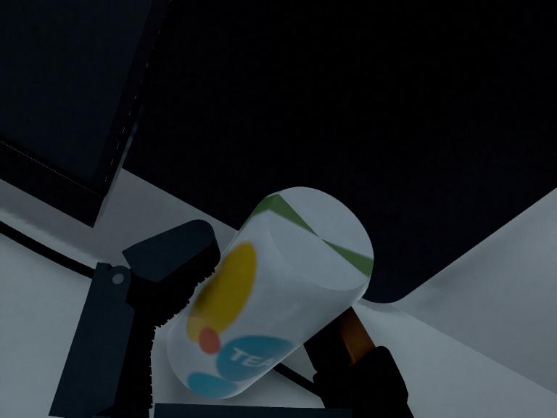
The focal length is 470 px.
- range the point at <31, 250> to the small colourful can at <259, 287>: 16.9 centimetres
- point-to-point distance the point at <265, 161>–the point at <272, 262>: 13.6 centimetres
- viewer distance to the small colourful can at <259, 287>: 16.8 centimetres
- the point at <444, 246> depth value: 30.3 centimetres
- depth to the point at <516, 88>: 22.8 centimetres
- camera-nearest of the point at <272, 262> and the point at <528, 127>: The point at <272, 262>
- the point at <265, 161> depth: 29.0 centimetres
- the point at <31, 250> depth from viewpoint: 26.9 centimetres
